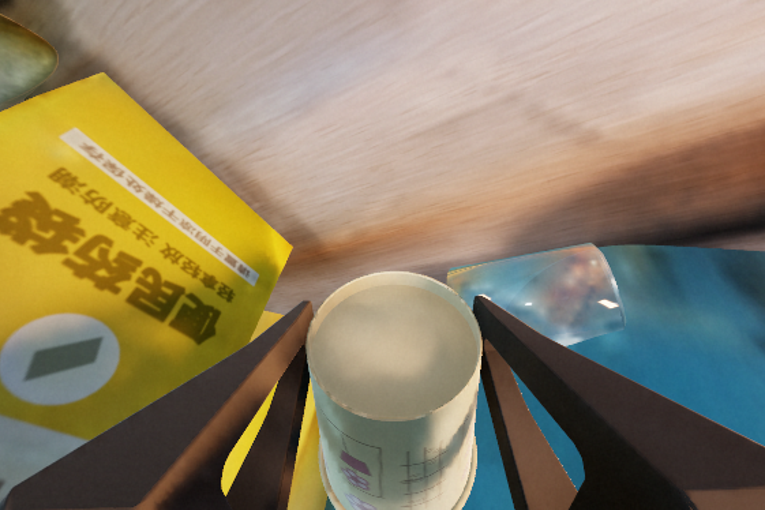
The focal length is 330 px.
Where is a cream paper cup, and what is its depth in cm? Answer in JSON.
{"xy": [402, 434], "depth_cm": 8.5}
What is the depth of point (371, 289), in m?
0.127
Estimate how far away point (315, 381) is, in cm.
9.1
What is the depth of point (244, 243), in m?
0.196
